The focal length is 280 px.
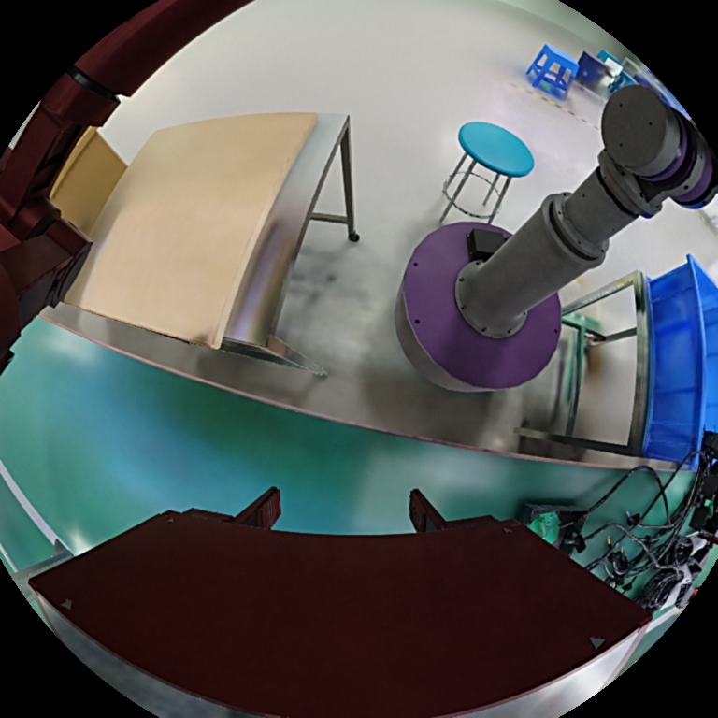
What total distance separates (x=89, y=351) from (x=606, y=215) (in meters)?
0.78

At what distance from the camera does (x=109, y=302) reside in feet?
1.39

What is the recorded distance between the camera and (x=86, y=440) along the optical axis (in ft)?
0.84

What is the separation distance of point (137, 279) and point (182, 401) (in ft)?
1.20

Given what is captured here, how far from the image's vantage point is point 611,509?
234mm

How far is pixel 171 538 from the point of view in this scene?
0.07 m

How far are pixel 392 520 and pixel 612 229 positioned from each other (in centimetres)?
51.4

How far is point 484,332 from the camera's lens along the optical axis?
0.76m

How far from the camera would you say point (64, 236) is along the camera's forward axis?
0.11 meters

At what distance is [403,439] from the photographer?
0.26 metres

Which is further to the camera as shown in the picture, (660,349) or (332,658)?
(660,349)

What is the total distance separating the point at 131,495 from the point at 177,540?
299 mm

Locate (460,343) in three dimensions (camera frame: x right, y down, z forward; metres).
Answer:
(0.288, -0.044, 0.767)

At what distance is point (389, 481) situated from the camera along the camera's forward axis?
250 millimetres

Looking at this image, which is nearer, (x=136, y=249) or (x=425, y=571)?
(x=425, y=571)

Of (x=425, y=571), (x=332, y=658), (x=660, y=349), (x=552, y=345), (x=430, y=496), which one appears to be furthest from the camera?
(x=552, y=345)

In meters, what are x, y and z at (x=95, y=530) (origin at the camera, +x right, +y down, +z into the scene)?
(-0.399, 0.260, 0.236)
